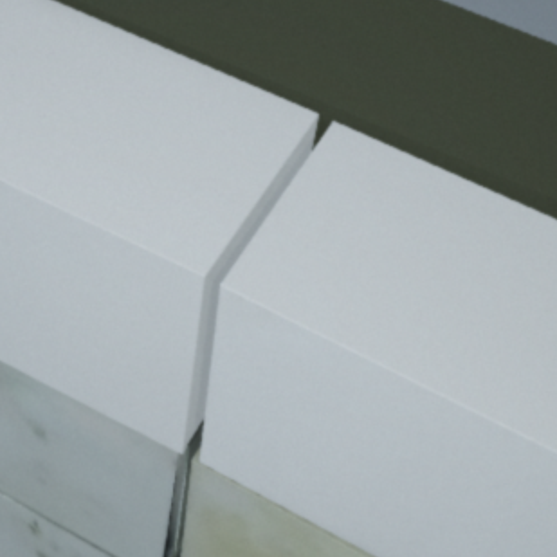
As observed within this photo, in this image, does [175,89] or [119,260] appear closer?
[119,260]

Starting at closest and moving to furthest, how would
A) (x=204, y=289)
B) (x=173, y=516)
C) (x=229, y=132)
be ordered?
(x=204, y=289) < (x=229, y=132) < (x=173, y=516)

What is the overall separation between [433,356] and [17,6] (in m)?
0.447

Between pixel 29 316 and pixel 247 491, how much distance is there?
8.45 inches

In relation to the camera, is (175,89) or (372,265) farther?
(175,89)

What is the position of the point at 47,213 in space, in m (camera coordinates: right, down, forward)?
(-0.158, -0.045, 0.799)

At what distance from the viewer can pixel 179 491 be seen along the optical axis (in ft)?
3.250

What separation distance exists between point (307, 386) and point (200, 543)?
0.916 feet

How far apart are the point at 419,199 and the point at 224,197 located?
14.2 centimetres

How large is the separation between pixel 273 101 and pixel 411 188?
0.131m

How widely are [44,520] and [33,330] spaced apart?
0.280 m

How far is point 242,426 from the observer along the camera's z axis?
2.825 feet

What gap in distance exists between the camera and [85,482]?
1.031 metres

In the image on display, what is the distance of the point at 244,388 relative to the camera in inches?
32.61

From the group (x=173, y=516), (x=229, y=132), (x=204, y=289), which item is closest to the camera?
(x=204, y=289)

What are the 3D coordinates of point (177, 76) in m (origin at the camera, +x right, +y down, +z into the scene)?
(-0.079, -0.157, 0.892)

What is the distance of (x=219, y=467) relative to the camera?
36.06 inches

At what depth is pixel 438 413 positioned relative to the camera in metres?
0.739

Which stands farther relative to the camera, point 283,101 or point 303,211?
point 283,101

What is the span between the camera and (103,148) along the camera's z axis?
0.830m

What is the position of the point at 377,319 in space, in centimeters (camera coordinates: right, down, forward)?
(6.5, 2.7, 75.9)

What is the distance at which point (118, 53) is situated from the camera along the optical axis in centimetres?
90.1

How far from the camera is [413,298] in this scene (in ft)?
2.542
